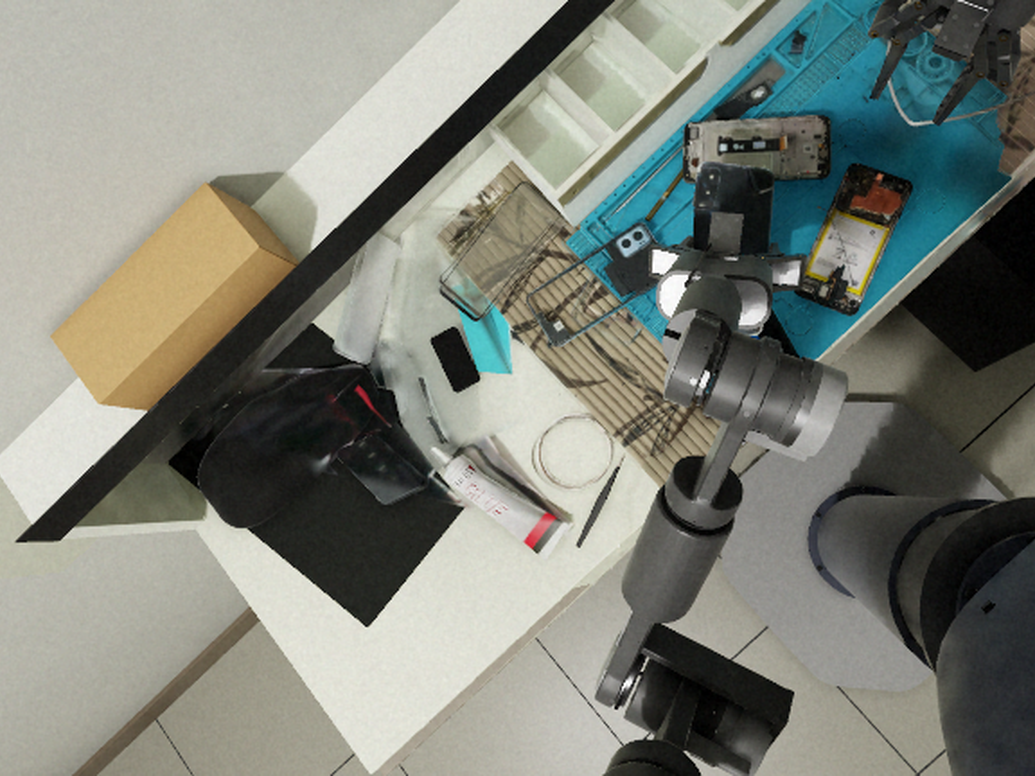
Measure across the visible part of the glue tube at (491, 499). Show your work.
Real size: about 15.1 cm
Edges: (444, 468), (556, 542)
Size in the image = sqrt((556 - 444)^2 + (542 - 468)^2) = 134 px
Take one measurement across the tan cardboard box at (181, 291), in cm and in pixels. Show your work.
Real size: about 21.3 cm
Edges: (85, 386), (259, 215)
Size in the image = sqrt((259 - 85)^2 + (386 - 215)^2) = 244 px
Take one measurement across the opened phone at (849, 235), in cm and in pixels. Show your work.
Real size: about 7.1 cm
Edges: (823, 224), (883, 251)
Size in the image = sqrt((883 - 823)^2 + (251 - 224)^2) = 66 px
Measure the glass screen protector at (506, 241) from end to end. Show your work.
Real size: about 16.7 cm
Edges: (456, 306), (542, 196)
Size in the image = sqrt((542 - 456)^2 + (306 - 196)^2) = 140 px
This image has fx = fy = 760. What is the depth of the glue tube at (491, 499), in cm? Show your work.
Depth = focal length * real size / size in the image = 760 * 15.1 / 134 = 85.6 cm
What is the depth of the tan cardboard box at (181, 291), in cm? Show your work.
Depth = focal length * real size / size in the image = 760 * 21.3 / 244 = 66.3 cm
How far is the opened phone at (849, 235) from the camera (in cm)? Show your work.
Depth = focal length * real size / size in the image = 760 * 7.1 / 66 = 81.8 cm
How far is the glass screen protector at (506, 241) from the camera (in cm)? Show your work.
Depth = focal length * real size / size in the image = 760 * 16.7 / 140 = 90.7 cm
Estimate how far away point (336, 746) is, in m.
1.635
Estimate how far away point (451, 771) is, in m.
1.581
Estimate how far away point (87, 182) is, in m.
0.600
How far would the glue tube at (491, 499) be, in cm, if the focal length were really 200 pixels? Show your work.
Depth = focal length * real size / size in the image = 200 * 15.1 / 134 = 22.5 cm
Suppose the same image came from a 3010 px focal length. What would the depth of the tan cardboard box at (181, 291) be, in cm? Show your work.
Depth = focal length * real size / size in the image = 3010 * 21.3 / 244 = 262.8 cm
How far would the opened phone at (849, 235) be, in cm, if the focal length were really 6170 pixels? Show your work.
Depth = focal length * real size / size in the image = 6170 * 7.1 / 66 = 663.7 cm
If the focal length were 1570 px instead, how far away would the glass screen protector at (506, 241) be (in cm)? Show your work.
Depth = focal length * real size / size in the image = 1570 * 16.7 / 140 = 187.3 cm
